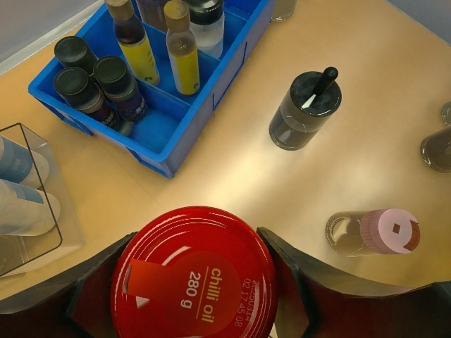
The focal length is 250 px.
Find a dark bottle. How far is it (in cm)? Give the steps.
Pixel: (133, 111)
Endpoints: (115, 106), (140, 94)
Apparent size = √((140 - 115)² + (106 - 94)²) = 28 px
Real size ≈ 3.8 cm
Depth = focal length · real size / apparent size = 250 · 3.8 / 28 = 33.9 cm
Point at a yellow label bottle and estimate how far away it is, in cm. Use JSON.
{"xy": [134, 34], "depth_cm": 29.8}
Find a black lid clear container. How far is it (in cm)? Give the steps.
Pixel: (323, 96)
Endpoints: (287, 91), (325, 123)
Apparent size = √((325 - 287)² + (123 - 91)²) = 50 px
Real size ≈ 6.1 cm
Depth = focal length · real size / apparent size = 250 · 6.1 / 50 = 30.5 cm
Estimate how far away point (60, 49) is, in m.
0.30
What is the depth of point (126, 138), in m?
0.29
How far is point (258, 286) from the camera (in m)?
0.10
